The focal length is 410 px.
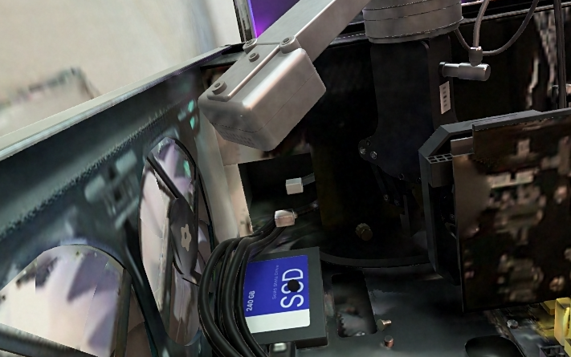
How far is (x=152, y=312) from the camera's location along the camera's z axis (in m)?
0.185

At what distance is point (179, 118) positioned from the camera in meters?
0.256

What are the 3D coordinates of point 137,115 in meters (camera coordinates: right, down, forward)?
(-0.070, -0.030, 0.197)

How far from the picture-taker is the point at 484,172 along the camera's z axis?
196 mm

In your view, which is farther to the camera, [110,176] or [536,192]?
[536,192]

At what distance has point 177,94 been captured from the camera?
0.258 meters

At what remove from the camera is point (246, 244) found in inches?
10.14

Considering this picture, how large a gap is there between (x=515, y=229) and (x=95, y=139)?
0.645ft

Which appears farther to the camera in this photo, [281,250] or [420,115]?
[281,250]

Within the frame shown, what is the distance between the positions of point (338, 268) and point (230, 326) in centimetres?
13.4

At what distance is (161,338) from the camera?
0.189 metres

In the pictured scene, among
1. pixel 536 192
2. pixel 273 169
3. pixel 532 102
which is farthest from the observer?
pixel 273 169

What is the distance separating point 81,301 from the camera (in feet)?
0.458

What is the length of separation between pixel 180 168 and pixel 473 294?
18.0cm

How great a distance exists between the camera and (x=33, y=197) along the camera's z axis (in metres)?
0.120

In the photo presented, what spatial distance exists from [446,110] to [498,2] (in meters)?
0.208

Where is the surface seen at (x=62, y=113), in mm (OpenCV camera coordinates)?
(-72, -21, 135)
